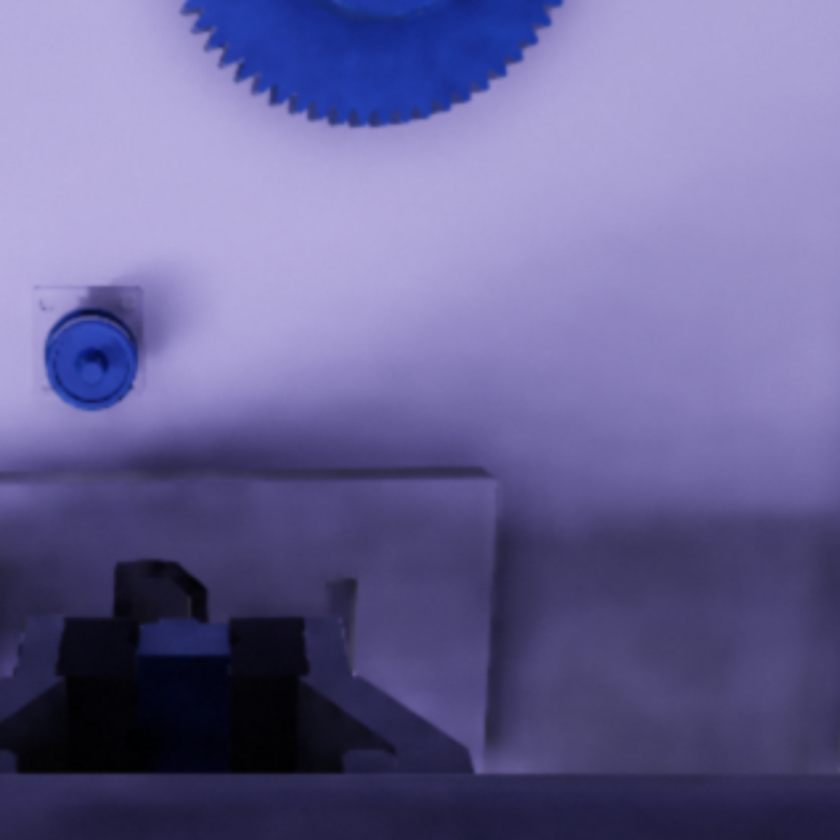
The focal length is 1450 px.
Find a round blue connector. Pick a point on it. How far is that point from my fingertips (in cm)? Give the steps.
Where the fingertips would meet: at (184, 658), depth ≈ 19.2 cm
Round blue connector: at (99, 372), depth ≈ 19.4 cm
Ahead = object depth - fingertip depth = 19.4 - 19.2 = 0.2 cm
Right of the fingertips ≈ -1.2 cm
Down from the fingertips ≈ -3.8 cm
Distance = √(ahead² + right² + down²) = √(0.2² + (-1.2)² + (-3.8)²) = 4.0 cm
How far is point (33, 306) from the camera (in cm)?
22.3
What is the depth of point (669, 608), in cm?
24.5
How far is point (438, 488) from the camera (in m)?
0.23
